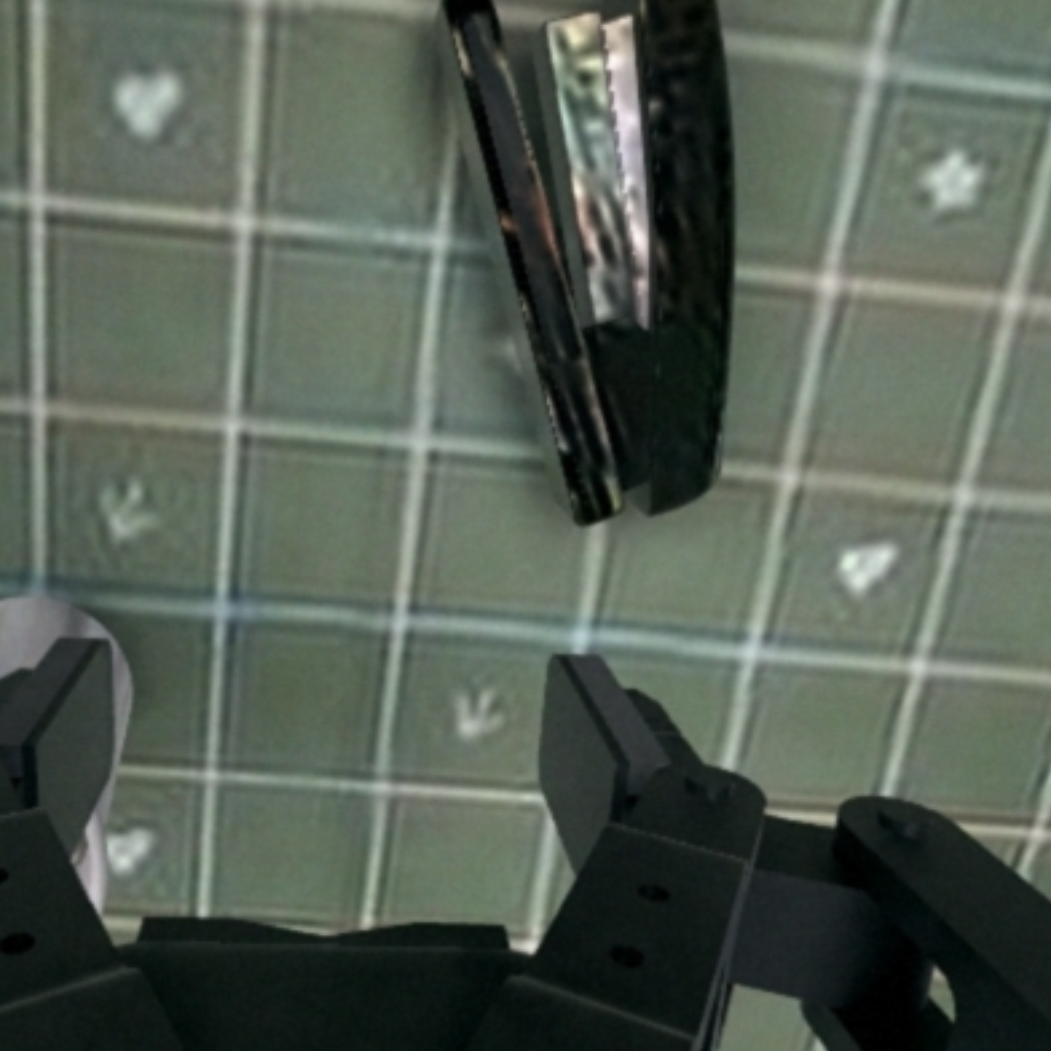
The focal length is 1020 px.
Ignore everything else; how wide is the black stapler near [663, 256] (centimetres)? I'd put it at 5.3 centimetres.
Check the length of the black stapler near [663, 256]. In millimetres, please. Estimated 109 millimetres.
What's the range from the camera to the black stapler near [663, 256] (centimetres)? 22.1 centimetres.
